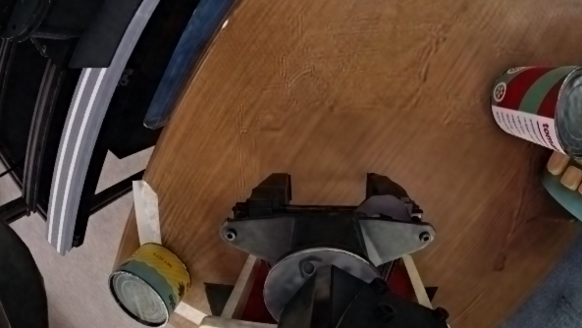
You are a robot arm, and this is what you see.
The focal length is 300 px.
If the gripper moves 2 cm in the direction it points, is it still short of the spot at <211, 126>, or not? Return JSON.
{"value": true}
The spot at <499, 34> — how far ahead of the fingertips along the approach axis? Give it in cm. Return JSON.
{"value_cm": 3}
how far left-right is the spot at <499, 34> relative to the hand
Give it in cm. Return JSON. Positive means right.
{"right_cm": 14}
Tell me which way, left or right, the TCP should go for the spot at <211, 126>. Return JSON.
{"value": "left"}
